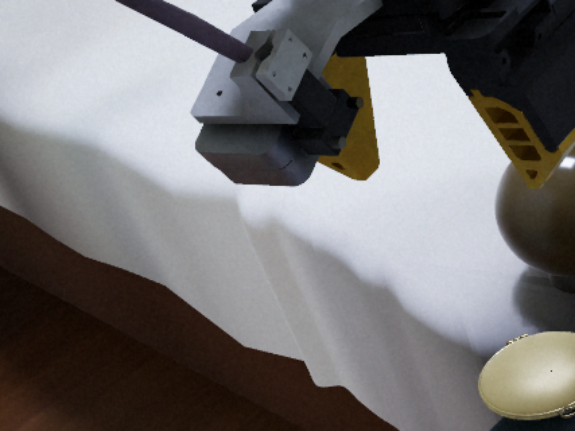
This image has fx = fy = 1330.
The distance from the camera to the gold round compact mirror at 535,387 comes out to 0.57 m.
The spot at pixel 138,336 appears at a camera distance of 2.10 m.
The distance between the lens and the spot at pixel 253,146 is 0.47 m.
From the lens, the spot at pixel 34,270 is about 2.34 m away.
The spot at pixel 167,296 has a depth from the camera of 1.89 m.
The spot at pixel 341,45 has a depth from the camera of 0.51 m.
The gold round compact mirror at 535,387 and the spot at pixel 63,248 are 1.63 m apart.
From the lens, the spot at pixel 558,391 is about 0.57 m away.
